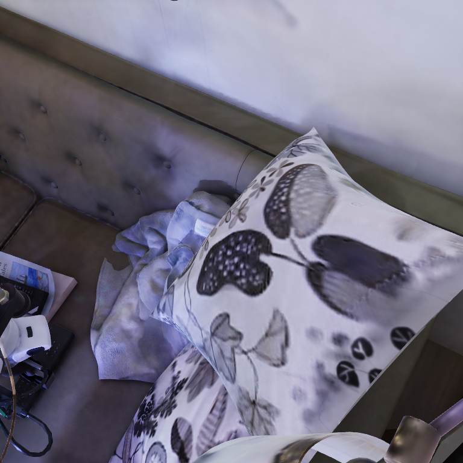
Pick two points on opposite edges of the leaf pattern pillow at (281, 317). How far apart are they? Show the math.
Physical span ≈ 36.7 cm
Opposite edges: (222, 382), (386, 203)
Apparent span = √((386 - 222)² + (382 - 203)²) = 243 px
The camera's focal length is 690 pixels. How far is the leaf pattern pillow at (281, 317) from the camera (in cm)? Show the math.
Depth = focal length · physical span / apparent span = 690 · 36.7 / 243 = 104.2 cm
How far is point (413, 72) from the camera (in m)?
1.07
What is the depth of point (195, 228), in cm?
131.2
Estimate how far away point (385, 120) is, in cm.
120.0
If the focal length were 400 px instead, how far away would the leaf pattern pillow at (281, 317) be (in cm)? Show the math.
Depth = focal length · physical span / apparent span = 400 · 36.7 / 243 = 60.4 cm
